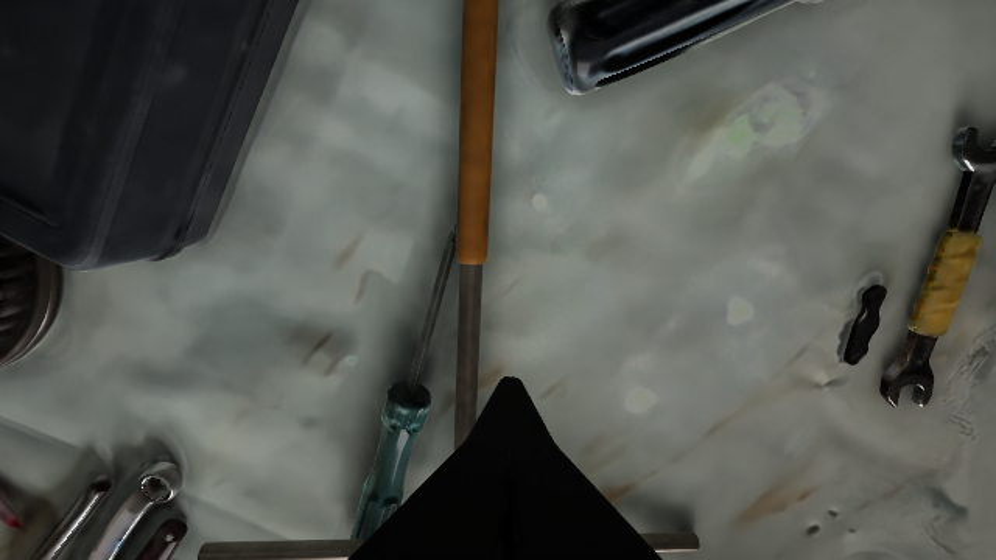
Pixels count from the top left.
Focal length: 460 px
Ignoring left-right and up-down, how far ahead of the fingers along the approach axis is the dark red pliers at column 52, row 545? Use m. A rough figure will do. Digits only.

0.03

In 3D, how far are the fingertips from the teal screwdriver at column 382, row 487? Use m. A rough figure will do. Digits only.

0.10

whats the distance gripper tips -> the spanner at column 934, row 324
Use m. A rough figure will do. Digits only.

0.16

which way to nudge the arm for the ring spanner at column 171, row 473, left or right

left

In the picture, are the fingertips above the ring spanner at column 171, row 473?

yes

